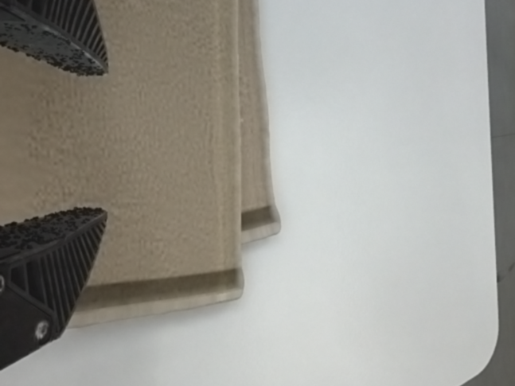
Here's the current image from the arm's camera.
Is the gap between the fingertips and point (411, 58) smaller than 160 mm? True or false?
False.
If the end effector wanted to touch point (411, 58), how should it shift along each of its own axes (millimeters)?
Right by 135 mm, up by 72 mm and forward by 237 mm.
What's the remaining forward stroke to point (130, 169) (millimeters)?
Around 76 mm.
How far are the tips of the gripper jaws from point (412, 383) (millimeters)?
Around 341 mm.
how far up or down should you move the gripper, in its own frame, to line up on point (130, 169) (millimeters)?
Down by 11 mm.
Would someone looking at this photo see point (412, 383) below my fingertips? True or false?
True.
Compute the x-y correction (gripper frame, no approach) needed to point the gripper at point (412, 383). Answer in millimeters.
Right by 140 mm and down by 185 mm.
